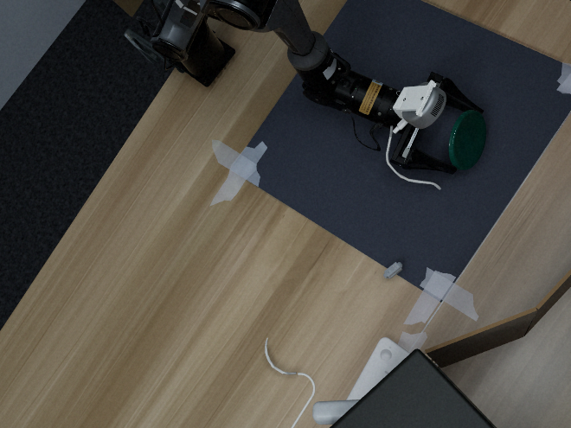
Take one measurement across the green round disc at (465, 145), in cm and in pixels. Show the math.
Physical size ≈ 8.7 cm
Edges: (460, 170), (474, 110)
Apparent size = sqrt((474 - 460)^2 + (170 - 110)^2) = 62 px
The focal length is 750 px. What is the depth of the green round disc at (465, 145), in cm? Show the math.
Distance from the camera = focal length * physical size / apparent size = 750 * 8.7 / 62 = 105.2 cm
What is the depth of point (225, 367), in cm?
118.5
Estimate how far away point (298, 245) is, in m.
1.189
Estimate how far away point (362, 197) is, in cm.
117.2
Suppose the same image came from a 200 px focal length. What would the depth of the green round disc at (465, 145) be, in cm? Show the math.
Distance from the camera = focal length * physical size / apparent size = 200 * 8.7 / 62 = 28.1 cm
